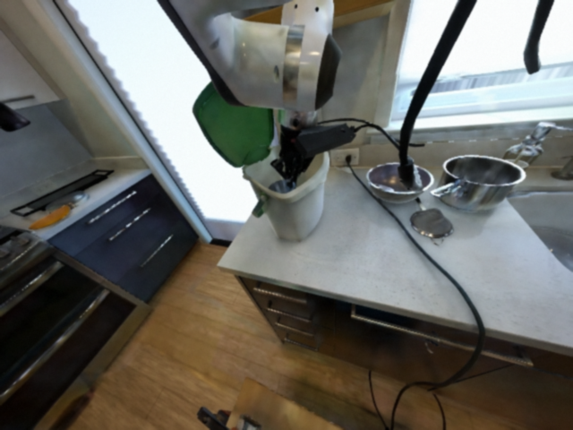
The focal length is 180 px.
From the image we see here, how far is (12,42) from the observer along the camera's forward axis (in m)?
0.976

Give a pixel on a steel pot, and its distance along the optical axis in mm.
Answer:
[483, 192], 492 mm

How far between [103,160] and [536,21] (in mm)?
2167

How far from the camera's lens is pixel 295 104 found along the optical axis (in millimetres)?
258

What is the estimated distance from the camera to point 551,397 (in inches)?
19.20

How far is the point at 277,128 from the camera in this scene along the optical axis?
0.861 m

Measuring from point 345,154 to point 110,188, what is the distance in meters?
1.513

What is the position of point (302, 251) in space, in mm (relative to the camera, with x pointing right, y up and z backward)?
(48, -110, -547)

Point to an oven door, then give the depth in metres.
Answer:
(43, 292), 0.913 metres

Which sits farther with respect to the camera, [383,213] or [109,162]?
[109,162]

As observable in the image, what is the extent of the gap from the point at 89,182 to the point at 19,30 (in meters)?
0.826

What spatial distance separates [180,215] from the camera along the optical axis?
167.7 cm

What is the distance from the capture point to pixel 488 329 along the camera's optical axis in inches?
13.47

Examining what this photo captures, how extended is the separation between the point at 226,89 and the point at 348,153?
27.09 inches

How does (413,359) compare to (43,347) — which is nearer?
(413,359)

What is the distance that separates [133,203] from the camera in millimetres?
1309

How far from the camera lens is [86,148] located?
1495 millimetres

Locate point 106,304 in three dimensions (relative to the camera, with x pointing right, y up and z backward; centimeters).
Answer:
(-116.2, -57.7, -116.4)

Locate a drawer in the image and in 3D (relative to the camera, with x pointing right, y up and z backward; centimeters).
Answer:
(99,223), at (-118.0, -5.4, -113.6)

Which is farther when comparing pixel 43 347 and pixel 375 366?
pixel 43 347
